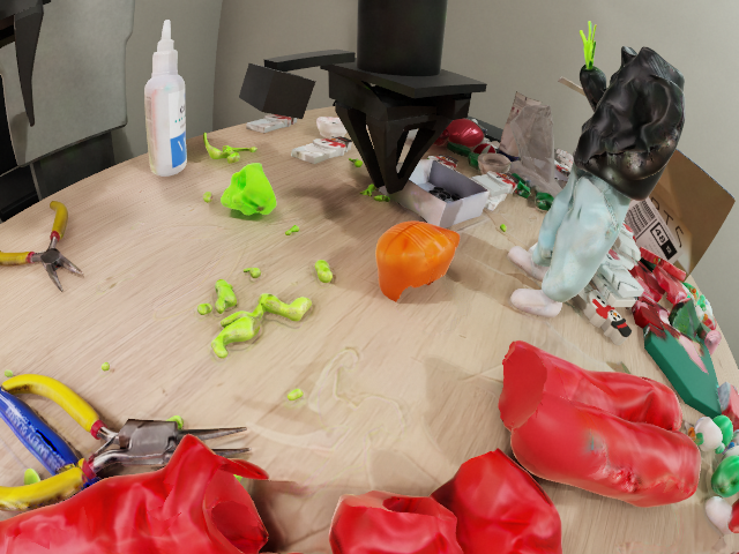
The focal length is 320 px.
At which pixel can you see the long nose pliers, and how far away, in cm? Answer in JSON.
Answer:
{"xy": [158, 444], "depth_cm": 8.9}

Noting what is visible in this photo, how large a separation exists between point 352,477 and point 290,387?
0.047 meters

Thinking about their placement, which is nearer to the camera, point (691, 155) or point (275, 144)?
point (275, 144)

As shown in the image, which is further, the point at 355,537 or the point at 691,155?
the point at 691,155

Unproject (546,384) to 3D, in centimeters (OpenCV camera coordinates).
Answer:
(6.8, 4.2, 10.8)

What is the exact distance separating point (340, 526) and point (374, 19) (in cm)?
23.0

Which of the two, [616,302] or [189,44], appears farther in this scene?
[189,44]

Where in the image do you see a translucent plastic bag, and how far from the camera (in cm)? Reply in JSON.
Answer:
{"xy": [539, 147], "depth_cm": 32.5}

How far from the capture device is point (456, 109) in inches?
7.31

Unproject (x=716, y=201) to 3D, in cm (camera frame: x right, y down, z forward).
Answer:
(44.7, -9.7, 23.5)

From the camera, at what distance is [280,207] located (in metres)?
0.237

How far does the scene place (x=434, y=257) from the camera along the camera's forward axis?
16.0 centimetres

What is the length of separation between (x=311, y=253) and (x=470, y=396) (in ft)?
0.415

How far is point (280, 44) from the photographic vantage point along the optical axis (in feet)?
4.445

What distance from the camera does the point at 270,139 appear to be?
35.2cm

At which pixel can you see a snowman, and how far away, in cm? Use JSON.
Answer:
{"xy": [269, 125], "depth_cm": 36.6}

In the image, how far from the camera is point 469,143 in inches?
18.60

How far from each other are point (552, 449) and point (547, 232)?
0.530 feet

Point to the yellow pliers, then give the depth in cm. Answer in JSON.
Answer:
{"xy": [10, 259], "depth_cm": 12.1}

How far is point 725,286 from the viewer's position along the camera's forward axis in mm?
855

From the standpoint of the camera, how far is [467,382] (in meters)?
0.151
